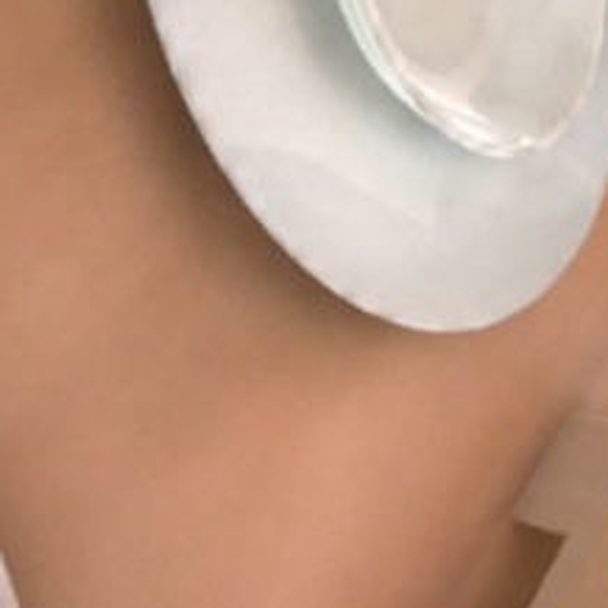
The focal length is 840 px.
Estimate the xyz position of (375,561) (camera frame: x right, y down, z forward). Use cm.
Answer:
(2.4, 9.3, 30.3)

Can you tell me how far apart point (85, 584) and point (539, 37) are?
0.260 m

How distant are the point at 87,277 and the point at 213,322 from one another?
0.149 feet

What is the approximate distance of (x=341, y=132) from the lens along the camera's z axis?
27.8 centimetres

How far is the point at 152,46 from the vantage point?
0.244 metres

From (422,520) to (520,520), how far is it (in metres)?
0.058

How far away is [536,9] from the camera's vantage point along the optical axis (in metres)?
0.342

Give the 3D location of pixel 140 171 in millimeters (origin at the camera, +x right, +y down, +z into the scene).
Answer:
(-47, -38, 239)

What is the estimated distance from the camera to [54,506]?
0.214 metres

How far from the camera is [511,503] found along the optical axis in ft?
1.195

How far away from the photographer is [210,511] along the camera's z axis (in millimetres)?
251

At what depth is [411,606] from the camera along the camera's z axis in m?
0.316

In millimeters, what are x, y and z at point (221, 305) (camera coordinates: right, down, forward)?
(-26, 1, 258)

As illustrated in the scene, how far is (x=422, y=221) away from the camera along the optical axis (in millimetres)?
299

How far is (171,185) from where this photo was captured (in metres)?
0.247
